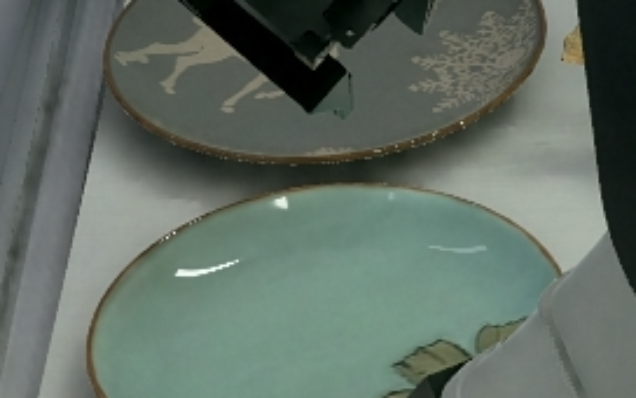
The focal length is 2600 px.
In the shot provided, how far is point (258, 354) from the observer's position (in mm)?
1097

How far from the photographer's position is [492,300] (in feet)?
3.64

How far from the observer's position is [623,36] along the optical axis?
57.4 centimetres

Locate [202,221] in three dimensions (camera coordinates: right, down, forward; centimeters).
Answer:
(-5.1, 1.0, 115.0)

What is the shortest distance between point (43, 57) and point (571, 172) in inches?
12.42

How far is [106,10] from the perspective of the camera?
1400 mm

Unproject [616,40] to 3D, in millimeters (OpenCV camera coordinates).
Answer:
(66, -35, 578)

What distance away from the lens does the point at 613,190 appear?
23.78 inches

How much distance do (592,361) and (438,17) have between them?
0.62 meters

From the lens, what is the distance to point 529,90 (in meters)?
1.26

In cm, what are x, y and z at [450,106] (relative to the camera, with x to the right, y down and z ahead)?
(6.3, -4.4, 123.2)

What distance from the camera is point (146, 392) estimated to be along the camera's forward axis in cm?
107.6

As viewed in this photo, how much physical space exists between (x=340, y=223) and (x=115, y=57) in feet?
0.59

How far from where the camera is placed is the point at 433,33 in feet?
4.24

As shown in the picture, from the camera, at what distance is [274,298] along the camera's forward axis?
1.13m
